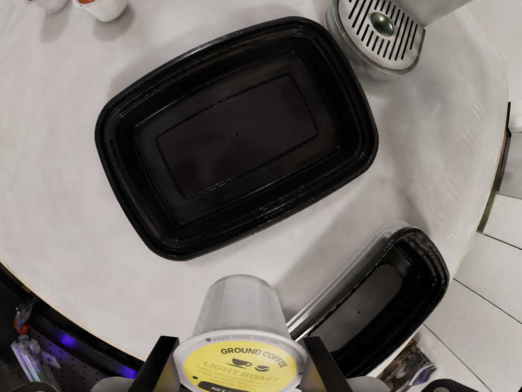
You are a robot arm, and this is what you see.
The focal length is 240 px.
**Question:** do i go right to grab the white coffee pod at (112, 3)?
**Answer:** no

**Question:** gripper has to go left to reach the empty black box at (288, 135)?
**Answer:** no

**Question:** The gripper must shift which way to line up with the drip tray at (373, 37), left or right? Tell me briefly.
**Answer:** Going by the photo, right.

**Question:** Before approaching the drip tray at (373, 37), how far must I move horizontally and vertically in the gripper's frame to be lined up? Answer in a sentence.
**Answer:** Move 0.124 m to the right and 0.213 m up.

